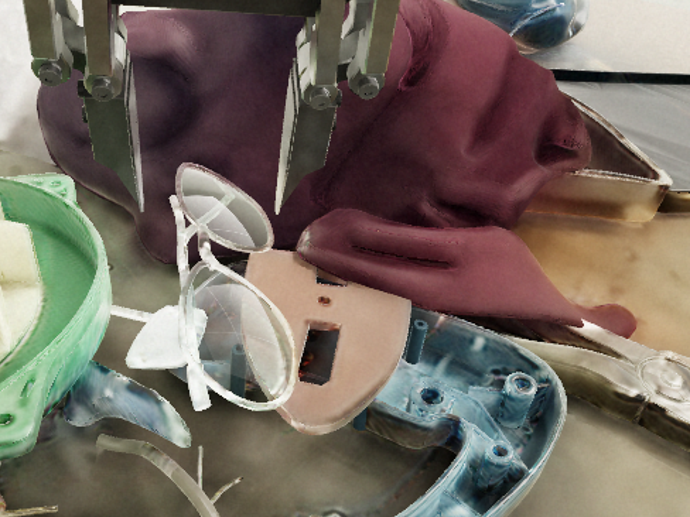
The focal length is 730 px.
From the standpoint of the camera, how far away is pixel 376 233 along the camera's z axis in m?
0.334

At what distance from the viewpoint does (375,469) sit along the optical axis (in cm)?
27.8

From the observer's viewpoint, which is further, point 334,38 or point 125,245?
point 125,245

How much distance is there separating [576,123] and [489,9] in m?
0.198

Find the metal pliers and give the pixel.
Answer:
(628,391)

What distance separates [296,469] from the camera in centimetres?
27.3

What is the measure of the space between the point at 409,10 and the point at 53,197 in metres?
0.178

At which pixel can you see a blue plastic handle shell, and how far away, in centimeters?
[448, 372], 32.4 centimeters

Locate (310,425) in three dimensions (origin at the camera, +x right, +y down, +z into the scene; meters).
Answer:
(-0.012, 0.057, 0.247)

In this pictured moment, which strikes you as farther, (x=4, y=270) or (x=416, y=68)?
(x=416, y=68)

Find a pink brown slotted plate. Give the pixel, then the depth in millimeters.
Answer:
(316, 307), 304 millimeters

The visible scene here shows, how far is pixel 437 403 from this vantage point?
301 mm

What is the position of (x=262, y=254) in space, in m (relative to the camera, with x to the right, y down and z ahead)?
(-0.038, -0.002, 0.332)

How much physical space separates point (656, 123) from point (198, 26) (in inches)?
14.92

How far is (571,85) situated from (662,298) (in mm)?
280

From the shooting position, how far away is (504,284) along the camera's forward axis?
32.8 centimetres

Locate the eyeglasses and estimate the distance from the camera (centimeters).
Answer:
(217,315), 25.9 centimeters

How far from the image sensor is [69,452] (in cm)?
26.6

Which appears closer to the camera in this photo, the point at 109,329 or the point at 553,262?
the point at 109,329

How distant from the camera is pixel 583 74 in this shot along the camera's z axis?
0.633 metres

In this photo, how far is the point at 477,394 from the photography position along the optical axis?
29.6cm
